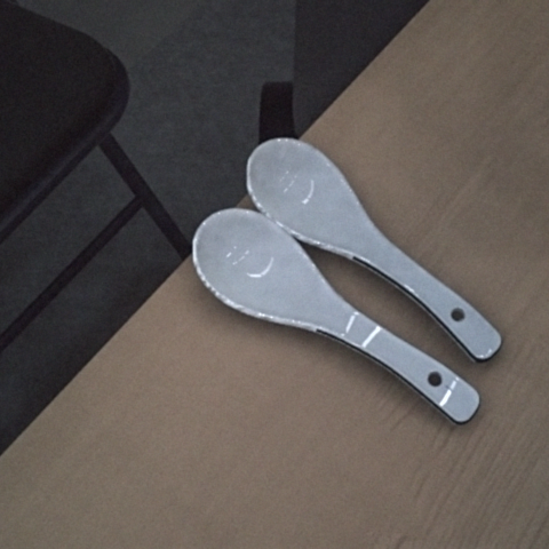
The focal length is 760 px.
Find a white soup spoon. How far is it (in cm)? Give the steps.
Position in the image: (252, 280)
Opposite edges: (200, 225), (465, 424)
Size in the image = sqrt((465 - 200)**2 + (424 - 225)**2) = 331 px
Real size ~ 13.5 cm
Depth = focal length * real size / size in the image = 760 * 13.5 / 331 = 31.0 cm
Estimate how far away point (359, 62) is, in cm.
72.8
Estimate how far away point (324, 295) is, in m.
0.319
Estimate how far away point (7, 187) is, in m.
0.606
